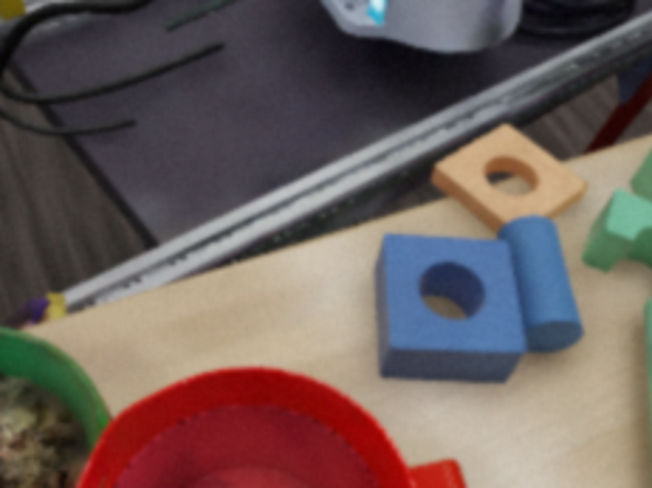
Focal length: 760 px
> In this image, which is closer: the spot at pixel x=605, y=156 or the spot at pixel x=334, y=373?
a: the spot at pixel x=605, y=156 b: the spot at pixel x=334, y=373
b
> Does the small green arch block at x=630, y=218 fall at a range of less than 40 in from the camera?
a: Yes b: No
a
> How far off is the spot at pixel x=421, y=100 from whoever took this picture?
a: 48.0 in b: 25.4 in
b
> I want the one farther from the camera, the spot at pixel x=388, y=49 or the spot at pixel x=554, y=435.
a: the spot at pixel x=554, y=435 b: the spot at pixel x=388, y=49
b
